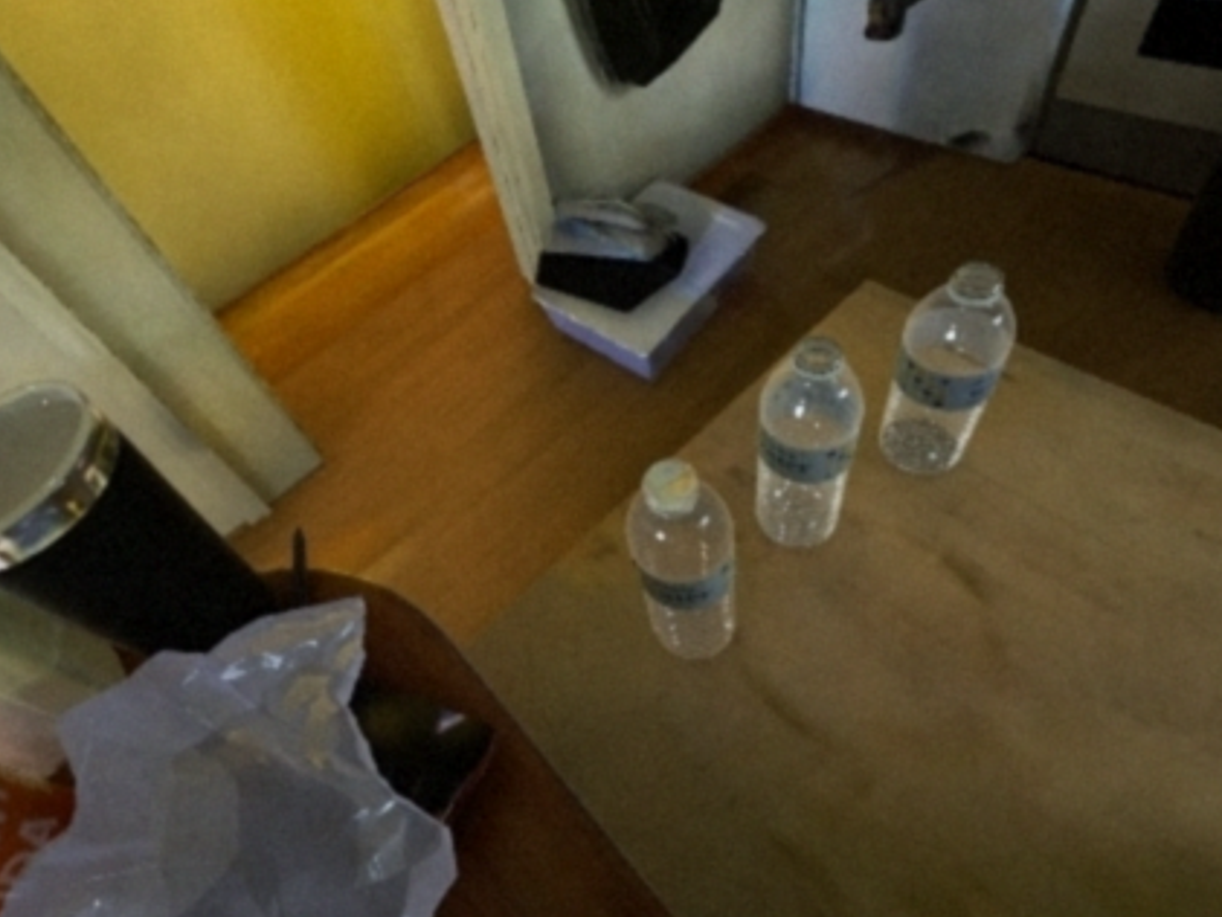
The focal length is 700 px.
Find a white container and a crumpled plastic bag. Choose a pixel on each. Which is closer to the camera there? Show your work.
White container: at (692, 248), depth ≈ 188.4 cm
Crumpled plastic bag: at (195, 834), depth ≈ 28.3 cm
Compare the depths: 28.3 < 188.4
Answer: crumpled plastic bag
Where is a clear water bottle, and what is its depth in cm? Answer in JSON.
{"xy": [802, 468], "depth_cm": 45.1}
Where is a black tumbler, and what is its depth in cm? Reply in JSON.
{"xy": [132, 570], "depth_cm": 32.3}
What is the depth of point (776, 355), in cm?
178.3
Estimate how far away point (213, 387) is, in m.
1.588
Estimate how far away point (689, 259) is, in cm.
186.1
